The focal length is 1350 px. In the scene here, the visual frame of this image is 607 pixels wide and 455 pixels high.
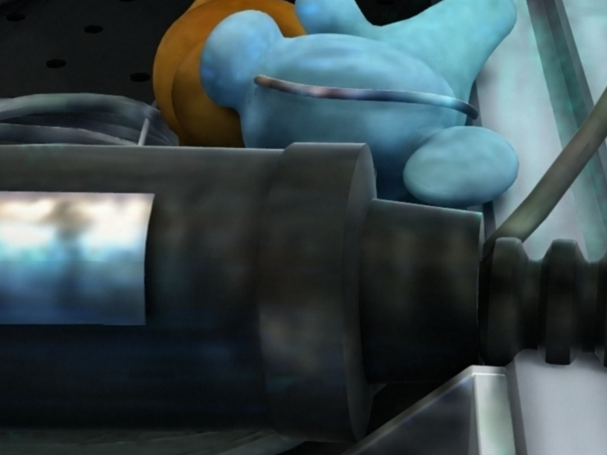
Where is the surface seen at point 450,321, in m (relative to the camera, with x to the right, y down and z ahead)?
(0.021, 0.013, 0.193)

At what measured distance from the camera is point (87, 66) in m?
0.38

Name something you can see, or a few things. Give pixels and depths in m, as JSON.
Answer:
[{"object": "black cylindrical handle", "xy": [144, 319], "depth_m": 0.189}]

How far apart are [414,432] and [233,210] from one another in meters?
0.04

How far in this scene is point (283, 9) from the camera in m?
0.28

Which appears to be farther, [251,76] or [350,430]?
[251,76]

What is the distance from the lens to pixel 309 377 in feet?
0.63

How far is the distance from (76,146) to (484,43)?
8.9 centimetres

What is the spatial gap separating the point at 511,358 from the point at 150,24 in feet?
0.78

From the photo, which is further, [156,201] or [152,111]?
[152,111]

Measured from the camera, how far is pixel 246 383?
0.639ft

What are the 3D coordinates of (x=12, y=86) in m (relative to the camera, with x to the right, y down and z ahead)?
(-0.079, -0.038, 0.364)

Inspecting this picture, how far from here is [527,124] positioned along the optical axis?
10.11 inches

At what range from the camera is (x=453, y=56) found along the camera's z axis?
0.841 ft

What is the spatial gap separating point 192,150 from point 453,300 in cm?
4.8

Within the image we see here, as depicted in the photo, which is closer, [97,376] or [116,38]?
[97,376]

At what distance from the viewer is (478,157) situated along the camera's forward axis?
226 millimetres

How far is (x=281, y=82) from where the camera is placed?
0.23m
